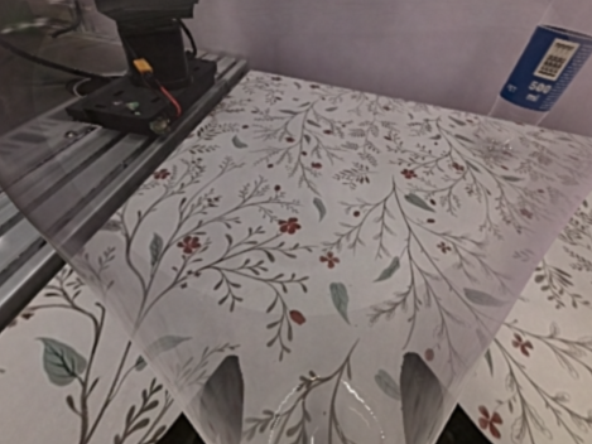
| the spot at pixel column 97, row 389 z distance from camera | 14.7 cm |
| which farther the clear bottle at column 376, row 199 or the spot at pixel column 519, row 363 | The spot at pixel column 519, row 363 |
| the spot at pixel column 153, row 413–the clear bottle at column 376, row 199 distance | 14.7 cm |
| the spot at pixel column 71, row 400 distance from lens | 14.3 cm |
| 3D distance between the spot at pixel column 519, row 363 and the spot at pixel column 71, row 400 | 25.0 cm |
